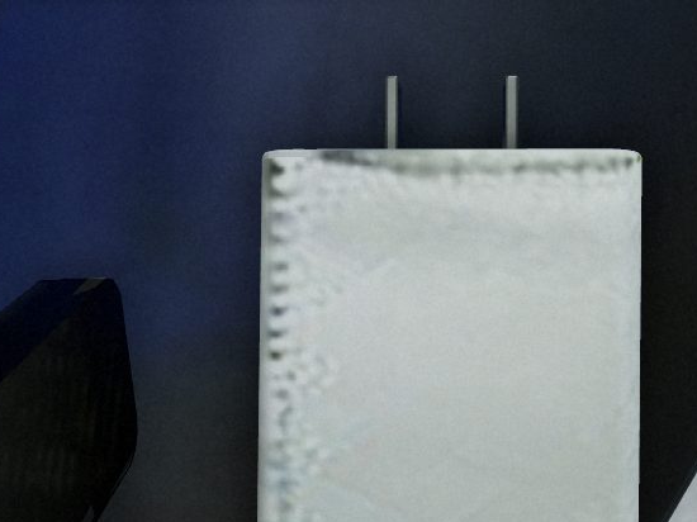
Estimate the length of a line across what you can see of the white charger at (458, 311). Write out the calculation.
Actual span ≈ 3.7 cm
Edge pixels: (260, 311), (639, 311)
Apparent span = 639 - 260 = 379 px
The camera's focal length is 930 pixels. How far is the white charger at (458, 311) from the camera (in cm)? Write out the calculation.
Distance from the camera = focal length × actual span / apparent span = 930 × 3.7 / 379 = 9.1 cm
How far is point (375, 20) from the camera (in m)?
0.109
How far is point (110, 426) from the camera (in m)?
0.095
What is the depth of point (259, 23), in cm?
10.9
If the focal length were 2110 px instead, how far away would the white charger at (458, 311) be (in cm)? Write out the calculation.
Distance from the camera = focal length × actual span / apparent span = 2110 × 3.7 / 379 = 20.6 cm
